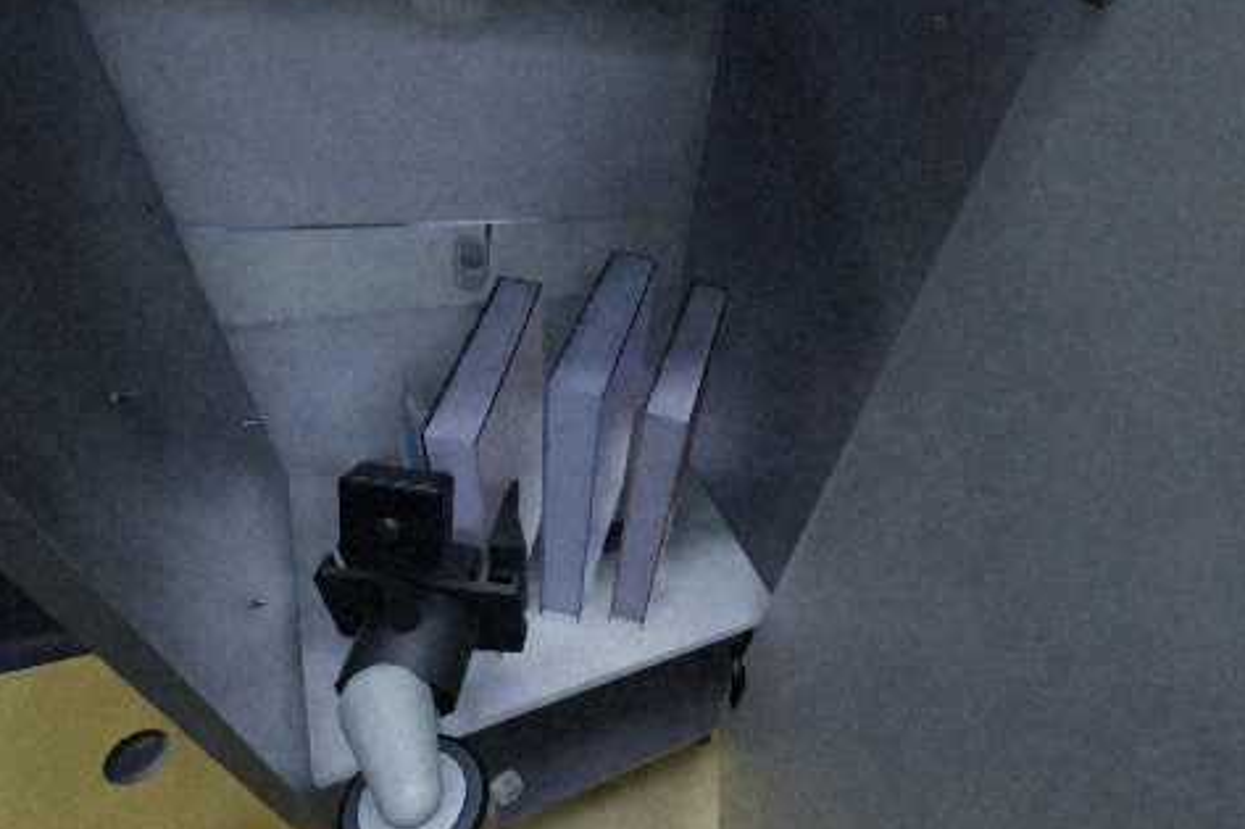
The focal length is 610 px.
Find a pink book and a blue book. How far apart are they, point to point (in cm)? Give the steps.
Pink book: at (638, 577), depth ≈ 47.3 cm
Blue book: at (585, 514), depth ≈ 41.6 cm
Offset across the image ≈ 6.0 cm
Depth offset = 47.3 - 41.6 = 5.7 cm
Straight-line distance = √(offset across the image² + depth offset²) = √(6.0² + 5.7²) = 8.3 cm
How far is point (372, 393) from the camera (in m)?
0.54
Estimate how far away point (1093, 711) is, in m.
0.17
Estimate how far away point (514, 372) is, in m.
0.37
